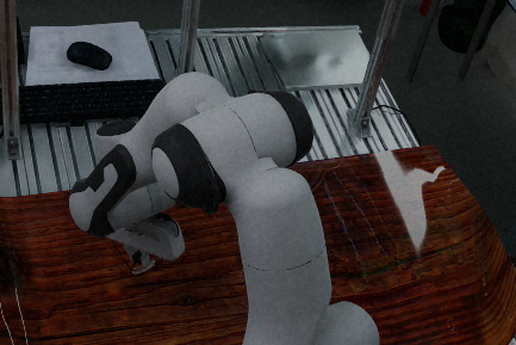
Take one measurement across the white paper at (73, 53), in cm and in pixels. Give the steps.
Actual span: about 28.0 cm
Opposite edges: (28, 56), (150, 50)
Span in pixels = sqrt((150 - 28)^2 + (56 - 50)^2) = 122 px
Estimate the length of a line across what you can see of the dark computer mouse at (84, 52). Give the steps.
Actual span: about 10.1 cm
Opposite edges: (68, 48), (111, 61)
Span in pixels = sqrt((111 - 68)^2 + (61 - 48)^2) = 45 px
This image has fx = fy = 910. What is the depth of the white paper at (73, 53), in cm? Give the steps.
Distance = focal length * actual span / span in pixels = 910 * 28.0 / 122 = 208.9 cm
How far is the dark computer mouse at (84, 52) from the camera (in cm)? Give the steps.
Distance = focal length * actual span / span in pixels = 910 * 10.1 / 45 = 204.2 cm
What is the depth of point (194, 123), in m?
1.12
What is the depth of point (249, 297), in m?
1.18
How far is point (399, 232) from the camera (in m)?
1.99
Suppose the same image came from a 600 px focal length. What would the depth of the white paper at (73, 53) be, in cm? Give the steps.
Distance = focal length * actual span / span in pixels = 600 * 28.0 / 122 = 137.7 cm
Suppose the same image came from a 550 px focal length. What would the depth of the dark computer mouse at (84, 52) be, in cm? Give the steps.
Distance = focal length * actual span / span in pixels = 550 * 10.1 / 45 = 123.4 cm
